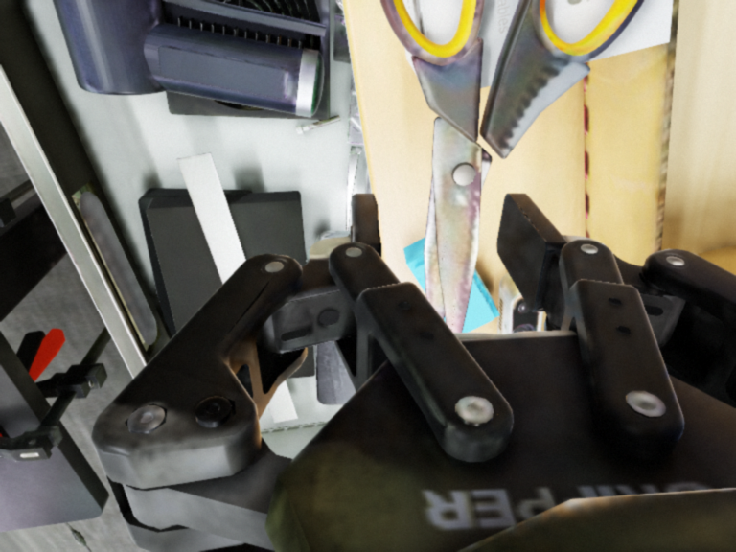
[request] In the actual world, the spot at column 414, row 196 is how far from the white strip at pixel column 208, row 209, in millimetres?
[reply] ~194 mm
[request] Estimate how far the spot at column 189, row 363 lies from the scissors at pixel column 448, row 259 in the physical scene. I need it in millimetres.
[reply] ~139 mm
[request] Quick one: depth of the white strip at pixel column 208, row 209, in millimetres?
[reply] ~412 mm
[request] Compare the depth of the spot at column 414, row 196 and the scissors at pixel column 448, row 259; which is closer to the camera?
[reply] the scissors at pixel column 448, row 259
